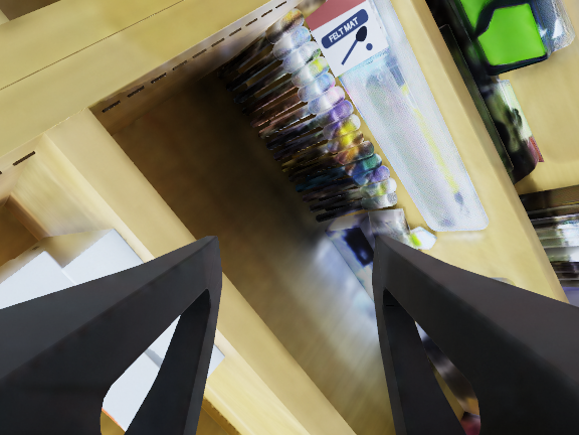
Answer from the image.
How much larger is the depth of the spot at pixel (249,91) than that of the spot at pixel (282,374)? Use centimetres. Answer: 30.5 cm
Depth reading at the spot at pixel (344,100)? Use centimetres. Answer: 53.8 cm
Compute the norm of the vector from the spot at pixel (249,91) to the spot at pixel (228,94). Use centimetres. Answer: 4.2 cm
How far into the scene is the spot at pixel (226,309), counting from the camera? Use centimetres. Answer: 26.1 cm
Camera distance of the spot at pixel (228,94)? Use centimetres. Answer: 61.1 cm
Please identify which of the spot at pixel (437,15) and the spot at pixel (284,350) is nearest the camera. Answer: the spot at pixel (284,350)
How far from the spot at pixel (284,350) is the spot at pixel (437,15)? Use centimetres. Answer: 68.2 cm
